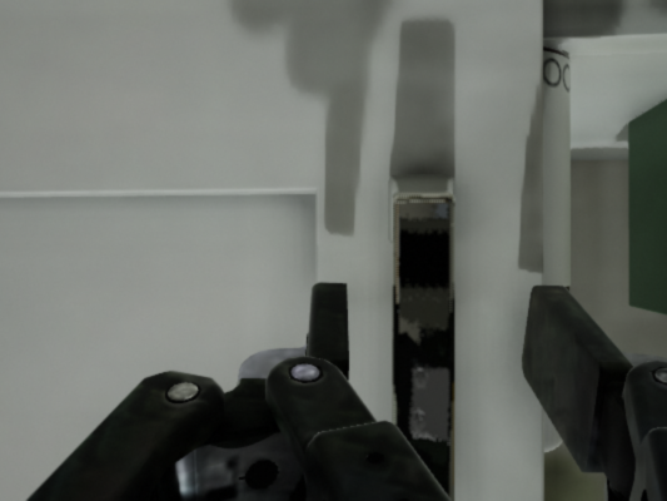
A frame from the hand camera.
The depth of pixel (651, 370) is 12.6 centimetres.
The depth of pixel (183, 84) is 19.8 centimetres.
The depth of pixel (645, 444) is 10.6 centimetres.
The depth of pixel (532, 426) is 18.9 centimetres.
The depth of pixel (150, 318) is 20.8 centimetres.
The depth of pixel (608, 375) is 13.3 centimetres.
